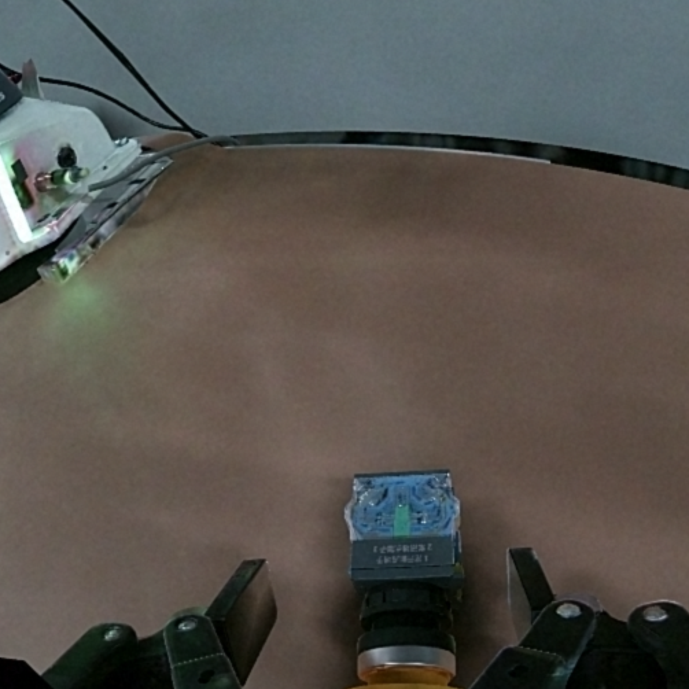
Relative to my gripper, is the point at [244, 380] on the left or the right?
left
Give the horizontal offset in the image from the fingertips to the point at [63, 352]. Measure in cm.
left by 21.7 cm
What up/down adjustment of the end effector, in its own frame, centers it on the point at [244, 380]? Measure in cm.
up by 5.3 cm
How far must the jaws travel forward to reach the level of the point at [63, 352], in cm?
about 12.9 cm
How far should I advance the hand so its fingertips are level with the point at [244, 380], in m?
about 0.097 m
